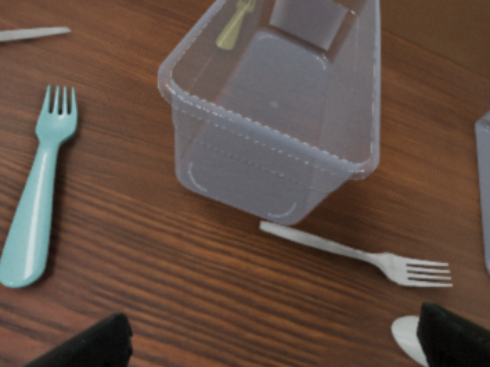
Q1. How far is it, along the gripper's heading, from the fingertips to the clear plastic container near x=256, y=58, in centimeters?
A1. 31.6 cm.

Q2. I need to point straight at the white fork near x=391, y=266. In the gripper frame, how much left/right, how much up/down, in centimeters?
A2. Move 10.7 cm to the right and 7.0 cm down.

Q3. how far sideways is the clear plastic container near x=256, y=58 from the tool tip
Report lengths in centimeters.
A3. Just about 1.0 cm to the left.

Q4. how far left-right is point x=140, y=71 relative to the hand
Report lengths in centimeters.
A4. It's 12.5 cm to the left.

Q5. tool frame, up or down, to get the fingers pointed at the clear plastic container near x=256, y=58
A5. You'd move up.

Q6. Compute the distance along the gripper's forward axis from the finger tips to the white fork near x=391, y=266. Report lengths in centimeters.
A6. 13.1 cm from the fingertips.

